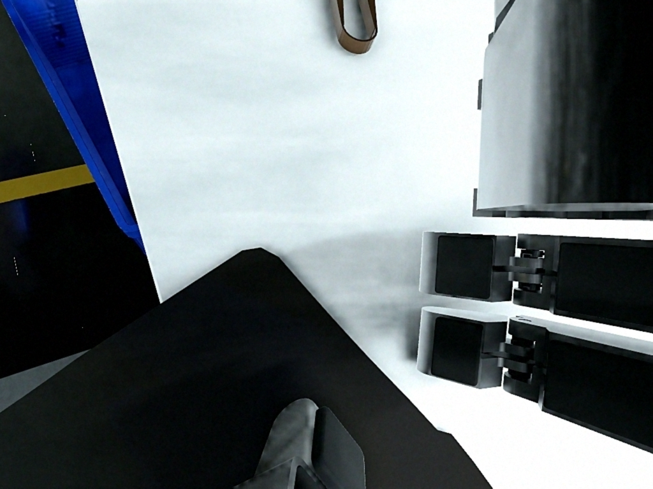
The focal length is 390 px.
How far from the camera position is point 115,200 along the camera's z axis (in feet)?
2.191

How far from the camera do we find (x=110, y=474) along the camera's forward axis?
11.8cm

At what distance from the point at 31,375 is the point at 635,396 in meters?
0.490

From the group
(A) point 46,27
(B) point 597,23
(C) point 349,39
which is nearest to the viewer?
(B) point 597,23

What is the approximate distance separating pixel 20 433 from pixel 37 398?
0.011 m

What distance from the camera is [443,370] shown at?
0.438ft

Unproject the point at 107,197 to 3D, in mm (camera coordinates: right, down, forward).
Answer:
(-375, -81, 664)

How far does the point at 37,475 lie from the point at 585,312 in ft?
0.554

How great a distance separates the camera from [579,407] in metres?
0.109

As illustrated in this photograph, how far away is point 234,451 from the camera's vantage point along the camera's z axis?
0.417ft

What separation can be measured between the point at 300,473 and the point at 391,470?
0.190ft

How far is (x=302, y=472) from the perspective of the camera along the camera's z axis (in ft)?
0.300

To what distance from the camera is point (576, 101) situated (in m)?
0.033

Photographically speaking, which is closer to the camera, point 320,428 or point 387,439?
point 320,428

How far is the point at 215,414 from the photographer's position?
0.423 ft

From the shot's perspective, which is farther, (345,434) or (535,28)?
(345,434)

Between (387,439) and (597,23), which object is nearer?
(597,23)

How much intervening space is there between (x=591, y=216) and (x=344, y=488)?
0.273ft

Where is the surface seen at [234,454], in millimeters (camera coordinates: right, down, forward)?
(-30, 69, 127)

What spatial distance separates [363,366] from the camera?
14.4cm

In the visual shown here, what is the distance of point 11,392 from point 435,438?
438mm

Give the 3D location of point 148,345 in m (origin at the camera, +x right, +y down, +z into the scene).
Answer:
(-0.060, 0.034, 0.130)

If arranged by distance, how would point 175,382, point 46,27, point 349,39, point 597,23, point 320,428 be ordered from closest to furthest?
point 597,23, point 320,428, point 175,382, point 349,39, point 46,27
